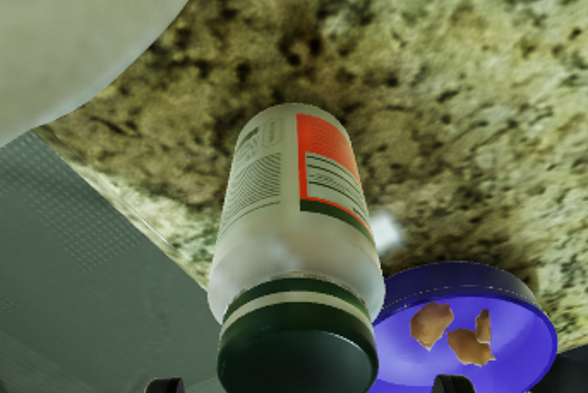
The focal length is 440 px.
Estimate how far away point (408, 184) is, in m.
0.203
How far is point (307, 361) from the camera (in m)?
0.103
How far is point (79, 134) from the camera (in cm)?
18.7
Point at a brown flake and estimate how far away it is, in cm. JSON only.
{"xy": [424, 330], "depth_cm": 23.2}
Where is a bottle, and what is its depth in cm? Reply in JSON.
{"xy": [302, 217], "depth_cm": 11.7}
